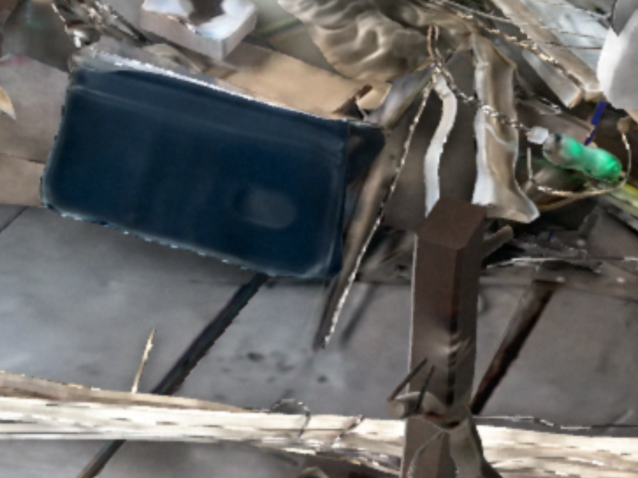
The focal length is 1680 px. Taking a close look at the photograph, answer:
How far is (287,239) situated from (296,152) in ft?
0.191

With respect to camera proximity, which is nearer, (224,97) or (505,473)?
(505,473)

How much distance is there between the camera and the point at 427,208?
107.4cm

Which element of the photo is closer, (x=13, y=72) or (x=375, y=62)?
(x=13, y=72)

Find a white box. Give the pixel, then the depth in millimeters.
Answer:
(190, 16), 1182 millimeters

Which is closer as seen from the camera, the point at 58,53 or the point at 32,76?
the point at 32,76

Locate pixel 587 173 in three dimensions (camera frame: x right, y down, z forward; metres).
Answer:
(0.176, -0.043, 1.103)

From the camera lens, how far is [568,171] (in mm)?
1115

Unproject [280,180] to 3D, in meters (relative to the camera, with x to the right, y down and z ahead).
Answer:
(-0.024, -0.036, 1.033)

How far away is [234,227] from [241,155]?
4.9 cm

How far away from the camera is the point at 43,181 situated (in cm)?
98.9

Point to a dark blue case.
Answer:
(141,146)

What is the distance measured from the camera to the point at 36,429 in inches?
34.00

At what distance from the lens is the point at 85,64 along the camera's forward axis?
3.400 feet

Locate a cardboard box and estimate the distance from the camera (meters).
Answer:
[21, 95], 1.058 meters

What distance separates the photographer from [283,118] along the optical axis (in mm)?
1048

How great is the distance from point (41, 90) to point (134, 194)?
116 millimetres

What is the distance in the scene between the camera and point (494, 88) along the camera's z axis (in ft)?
3.869

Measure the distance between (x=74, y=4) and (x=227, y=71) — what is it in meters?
0.118

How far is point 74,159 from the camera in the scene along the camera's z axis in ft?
3.282
